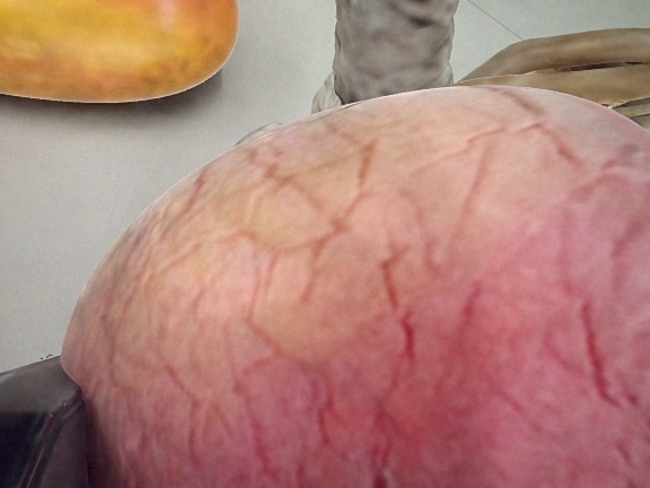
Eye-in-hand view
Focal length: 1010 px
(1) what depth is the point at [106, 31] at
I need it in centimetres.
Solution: It's about 27.1 cm away.
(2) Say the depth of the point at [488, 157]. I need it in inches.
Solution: Somewhere near 2.8 in.
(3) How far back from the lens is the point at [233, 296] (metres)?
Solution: I'd say 0.068 m.
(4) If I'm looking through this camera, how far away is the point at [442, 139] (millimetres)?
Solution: 72 mm, roughly.
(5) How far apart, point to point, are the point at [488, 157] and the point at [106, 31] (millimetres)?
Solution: I'd say 218 mm.
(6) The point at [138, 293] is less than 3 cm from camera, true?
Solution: no
